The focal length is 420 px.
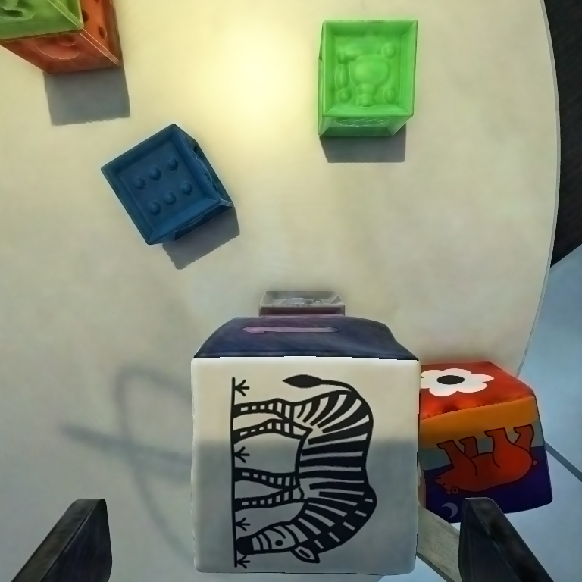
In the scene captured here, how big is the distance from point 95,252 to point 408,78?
250 millimetres

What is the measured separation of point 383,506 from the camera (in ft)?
0.460

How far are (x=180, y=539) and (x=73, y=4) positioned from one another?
1.293 feet

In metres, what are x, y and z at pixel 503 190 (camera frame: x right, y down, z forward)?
(0.157, -0.074, 0.309)

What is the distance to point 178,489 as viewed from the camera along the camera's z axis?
0.350 meters

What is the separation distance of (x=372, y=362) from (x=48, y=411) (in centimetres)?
31.3

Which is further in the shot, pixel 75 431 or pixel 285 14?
pixel 75 431

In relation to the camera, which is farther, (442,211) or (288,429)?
(442,211)

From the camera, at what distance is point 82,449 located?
13.60 inches

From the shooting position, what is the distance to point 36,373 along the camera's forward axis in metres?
0.336

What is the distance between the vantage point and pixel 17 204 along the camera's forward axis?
31.5cm

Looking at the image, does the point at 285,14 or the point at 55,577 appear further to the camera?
the point at 285,14

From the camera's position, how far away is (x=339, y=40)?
24.8 centimetres

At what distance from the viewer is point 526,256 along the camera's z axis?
12.44 inches

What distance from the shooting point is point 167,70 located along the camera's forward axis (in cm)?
29.9

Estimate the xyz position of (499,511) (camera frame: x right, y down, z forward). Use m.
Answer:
(0.047, 0.049, 0.094)

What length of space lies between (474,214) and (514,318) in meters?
0.087
